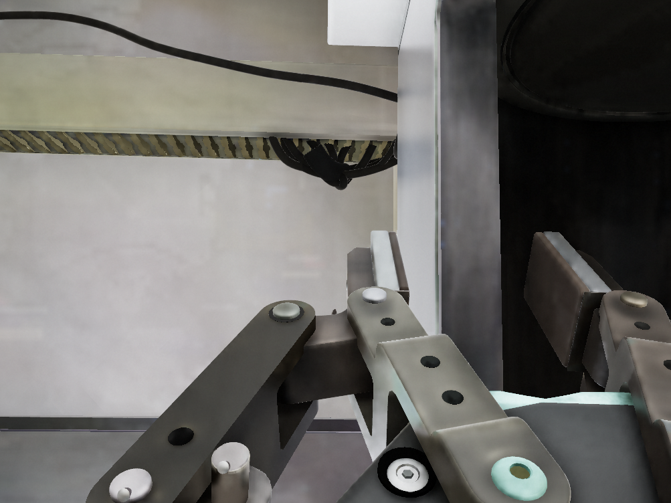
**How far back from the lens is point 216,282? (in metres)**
About 0.442 m

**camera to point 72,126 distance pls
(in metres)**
About 0.386 m

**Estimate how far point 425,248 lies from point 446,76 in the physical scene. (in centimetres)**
About 5.2 cm

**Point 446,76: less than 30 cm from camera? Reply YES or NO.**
YES

